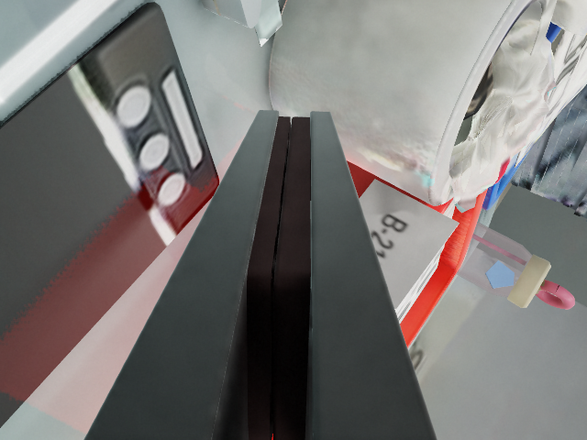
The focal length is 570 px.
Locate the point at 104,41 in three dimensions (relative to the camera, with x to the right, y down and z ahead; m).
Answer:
(-0.055, -0.051, 0.165)

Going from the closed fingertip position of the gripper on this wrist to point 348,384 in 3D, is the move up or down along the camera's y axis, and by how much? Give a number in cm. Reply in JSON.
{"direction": "down", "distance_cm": 1.8}

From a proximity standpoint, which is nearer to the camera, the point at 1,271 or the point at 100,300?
the point at 1,271

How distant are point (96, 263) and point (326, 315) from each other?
0.19 metres

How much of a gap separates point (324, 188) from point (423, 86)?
158 mm

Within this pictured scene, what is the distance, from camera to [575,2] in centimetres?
27.1

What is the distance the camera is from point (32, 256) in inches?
7.20

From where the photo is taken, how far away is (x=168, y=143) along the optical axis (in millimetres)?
211

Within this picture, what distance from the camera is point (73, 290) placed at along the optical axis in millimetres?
208

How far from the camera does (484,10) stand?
0.656ft

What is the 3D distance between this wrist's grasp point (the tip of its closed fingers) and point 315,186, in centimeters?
3.7

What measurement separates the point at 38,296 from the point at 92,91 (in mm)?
74

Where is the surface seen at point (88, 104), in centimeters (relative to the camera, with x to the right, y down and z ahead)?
(-6.1, -3.5, 17.1)

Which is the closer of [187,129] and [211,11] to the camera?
[211,11]

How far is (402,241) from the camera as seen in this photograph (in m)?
0.29

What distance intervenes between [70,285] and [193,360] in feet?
0.61

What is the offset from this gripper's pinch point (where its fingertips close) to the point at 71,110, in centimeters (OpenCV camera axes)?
(-6.5, -2.3, 6.8)

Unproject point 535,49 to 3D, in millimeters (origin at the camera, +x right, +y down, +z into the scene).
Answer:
(113, -80, 267)

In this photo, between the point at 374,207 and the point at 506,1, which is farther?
the point at 374,207

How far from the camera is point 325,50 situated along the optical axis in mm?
224

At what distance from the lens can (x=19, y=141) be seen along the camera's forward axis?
15.8 cm

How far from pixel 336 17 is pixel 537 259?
57.7cm

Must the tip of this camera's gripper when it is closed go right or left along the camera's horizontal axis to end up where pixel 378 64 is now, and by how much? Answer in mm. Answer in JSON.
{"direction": "right", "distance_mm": 32}

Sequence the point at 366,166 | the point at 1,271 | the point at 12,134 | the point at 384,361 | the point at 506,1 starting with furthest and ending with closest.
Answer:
1. the point at 366,166
2. the point at 506,1
3. the point at 1,271
4. the point at 12,134
5. the point at 384,361

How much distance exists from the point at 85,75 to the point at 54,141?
0.02 metres

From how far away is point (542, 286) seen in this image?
0.70m

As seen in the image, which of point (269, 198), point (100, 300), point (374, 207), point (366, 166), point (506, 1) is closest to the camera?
point (269, 198)
